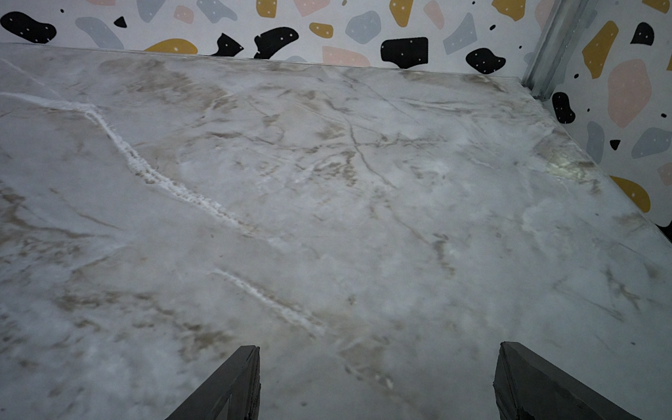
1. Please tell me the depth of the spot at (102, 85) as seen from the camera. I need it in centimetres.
About 36.0 cm from the camera.
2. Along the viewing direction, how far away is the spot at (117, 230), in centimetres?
Close to 24.2 cm.
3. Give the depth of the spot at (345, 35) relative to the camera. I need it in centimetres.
Maybe 47.5 cm.
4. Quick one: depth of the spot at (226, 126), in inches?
Roughly 13.2 in from the viewpoint.
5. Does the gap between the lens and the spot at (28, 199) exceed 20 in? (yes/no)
no
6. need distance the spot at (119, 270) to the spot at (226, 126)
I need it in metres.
Just about 0.150 m.
